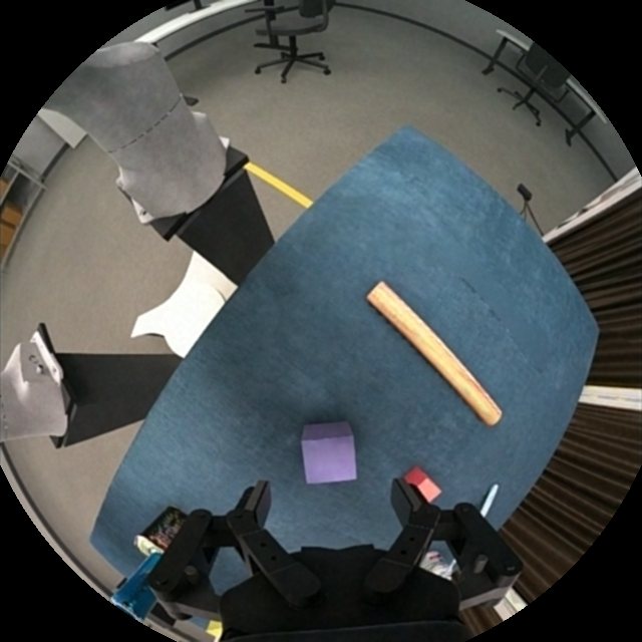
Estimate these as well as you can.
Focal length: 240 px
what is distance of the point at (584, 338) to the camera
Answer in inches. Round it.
11 in
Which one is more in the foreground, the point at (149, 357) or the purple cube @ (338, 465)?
the purple cube @ (338, 465)
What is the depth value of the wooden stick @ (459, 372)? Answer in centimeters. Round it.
24 cm
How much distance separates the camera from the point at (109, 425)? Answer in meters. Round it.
0.39 m
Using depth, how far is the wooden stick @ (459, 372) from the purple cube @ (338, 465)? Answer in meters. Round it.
0.17 m
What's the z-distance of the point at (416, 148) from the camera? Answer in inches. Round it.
12 in
